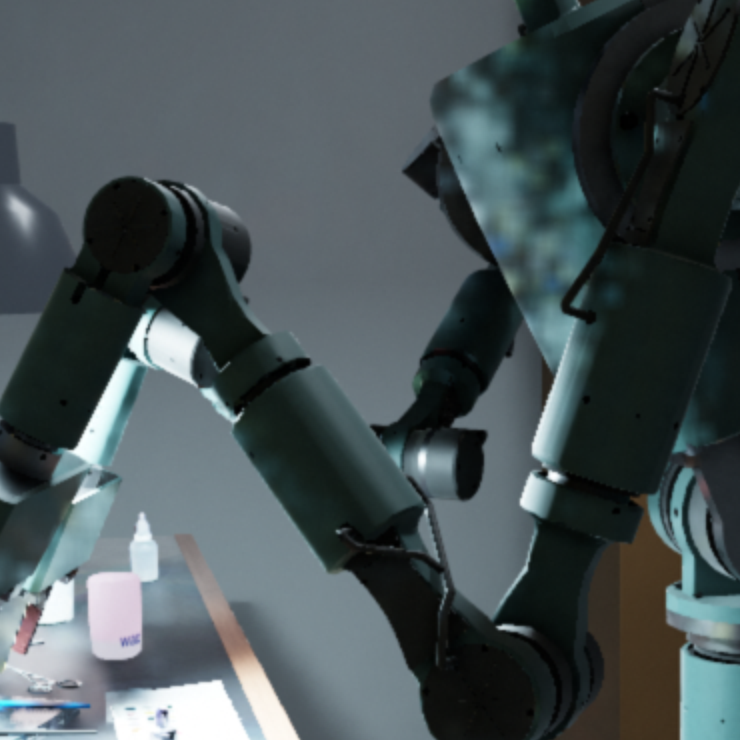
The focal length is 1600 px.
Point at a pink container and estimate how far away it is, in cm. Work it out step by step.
Location: (123, 611)
Edges: (115, 572), (115, 659)
Size in the image = 659 - 572 = 87 px
True size ≈ 7.9 cm
Depth = focal length × true size / size in the image = 1600 × 7.9 / 87 = 145.3 cm
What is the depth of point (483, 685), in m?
0.754
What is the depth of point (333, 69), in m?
2.843
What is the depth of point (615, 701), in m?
2.647
